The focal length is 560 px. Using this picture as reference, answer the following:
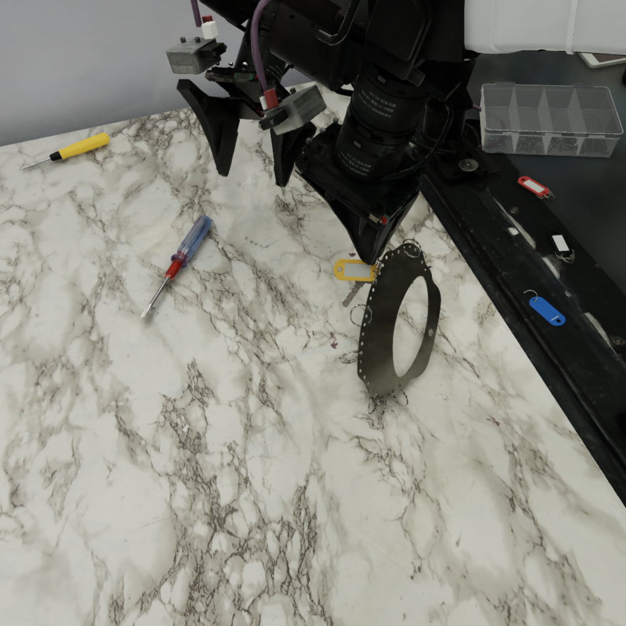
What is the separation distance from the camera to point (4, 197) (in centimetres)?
88.3

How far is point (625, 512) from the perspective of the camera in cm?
53.6

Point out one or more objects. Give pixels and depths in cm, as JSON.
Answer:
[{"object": "flat ring shaped plate", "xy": [382, 313], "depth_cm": 59.3}, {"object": "clear plastic compartment box", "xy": [533, 121], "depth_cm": 85.3}, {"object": "blue key tag", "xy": [552, 315], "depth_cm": 67.9}]

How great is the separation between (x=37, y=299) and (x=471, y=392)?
1.870ft

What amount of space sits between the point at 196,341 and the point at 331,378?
0.176m

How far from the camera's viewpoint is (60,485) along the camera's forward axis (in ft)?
1.915

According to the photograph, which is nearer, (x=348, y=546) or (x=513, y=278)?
(x=348, y=546)

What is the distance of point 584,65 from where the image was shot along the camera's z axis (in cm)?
102.7

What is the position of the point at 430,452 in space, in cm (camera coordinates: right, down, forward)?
(12.3, 14.6, 58.4)

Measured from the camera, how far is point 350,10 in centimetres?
35.3

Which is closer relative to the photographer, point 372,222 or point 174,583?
point 372,222

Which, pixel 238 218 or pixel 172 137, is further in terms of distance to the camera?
pixel 172 137

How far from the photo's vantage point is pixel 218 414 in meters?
0.625

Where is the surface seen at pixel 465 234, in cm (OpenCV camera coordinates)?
(21.2, -11.0, 77.6)

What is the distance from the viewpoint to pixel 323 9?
0.390m

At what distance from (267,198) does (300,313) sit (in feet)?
0.755

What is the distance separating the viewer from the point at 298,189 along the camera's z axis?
856mm

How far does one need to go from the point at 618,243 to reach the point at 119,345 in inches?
26.26
